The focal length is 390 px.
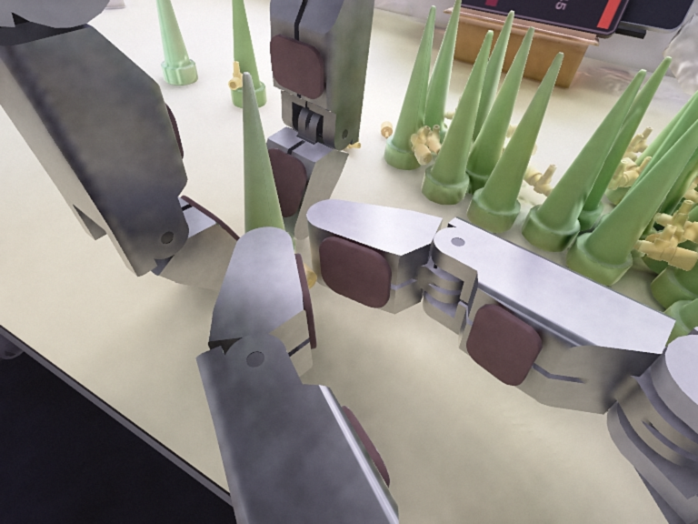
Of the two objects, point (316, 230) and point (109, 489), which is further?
point (109, 489)

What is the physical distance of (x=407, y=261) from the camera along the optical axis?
0.14 m

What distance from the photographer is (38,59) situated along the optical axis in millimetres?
83

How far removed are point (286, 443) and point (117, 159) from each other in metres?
0.09

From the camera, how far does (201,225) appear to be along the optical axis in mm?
152

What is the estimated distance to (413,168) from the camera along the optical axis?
11.19 inches

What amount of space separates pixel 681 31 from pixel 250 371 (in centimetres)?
49.1

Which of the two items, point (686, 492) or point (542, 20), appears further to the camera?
point (542, 20)

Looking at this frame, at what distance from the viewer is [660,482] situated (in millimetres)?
111

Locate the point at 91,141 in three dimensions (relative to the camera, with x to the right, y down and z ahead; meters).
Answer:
(-0.067, -0.031, 0.100)

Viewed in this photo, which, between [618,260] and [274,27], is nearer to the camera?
[274,27]

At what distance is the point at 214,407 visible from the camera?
3.77 inches

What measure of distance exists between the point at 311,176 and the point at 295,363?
3.83 inches

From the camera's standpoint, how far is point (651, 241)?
206 mm

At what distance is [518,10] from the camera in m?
0.39

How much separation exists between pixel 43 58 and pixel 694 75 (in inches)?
19.37

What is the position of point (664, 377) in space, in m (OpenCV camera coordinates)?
(0.084, 0.031, 0.103)
